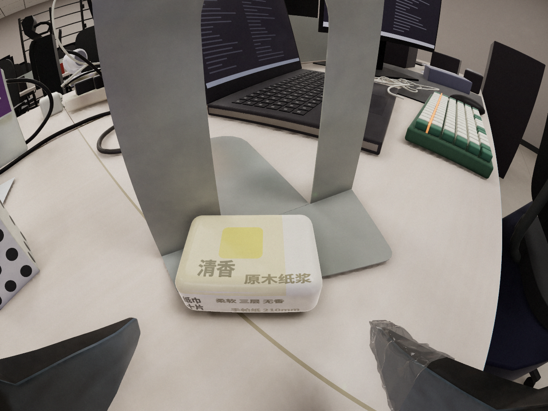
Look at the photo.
Measured from the camera, is the point at column 190, row 171 farther than the keyboard at column 444, row 128? Answer in JSON.
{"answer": false}
In three-dimensional space, how far apart are the keyboard at column 444, row 128 and the point at column 491, row 163? In centimeters, please. Roughly is fine. Answer in JSON.
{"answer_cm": 8}
Estimate how far from the lens the point at column 218, row 124 is. In centimeters, please. Roughly is fine. Answer in JSON.
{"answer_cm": 32}
Judging from the image, how far is the point at column 205, row 370 from the point at column 167, row 393? In centimeters, please. Roughly is fine. Answer in JSON.
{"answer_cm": 2}
